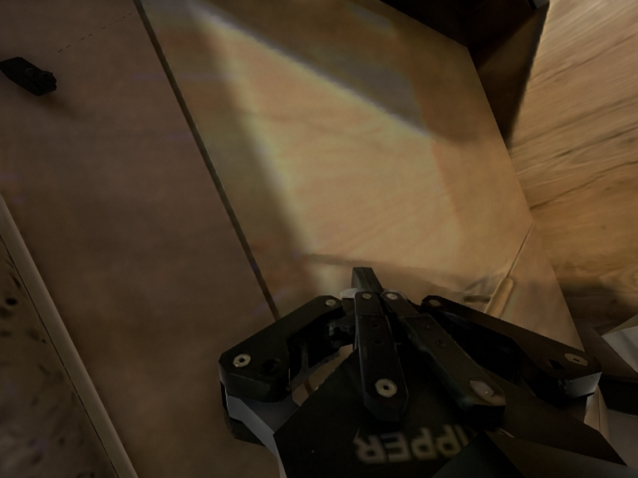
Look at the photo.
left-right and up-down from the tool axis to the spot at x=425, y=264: 0.074 m right, then 0.015 m down
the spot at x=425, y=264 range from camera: 0.238 m
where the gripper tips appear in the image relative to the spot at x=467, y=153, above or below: below
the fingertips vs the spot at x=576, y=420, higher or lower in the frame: higher
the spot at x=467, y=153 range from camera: 0.385 m
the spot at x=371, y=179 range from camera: 0.216 m
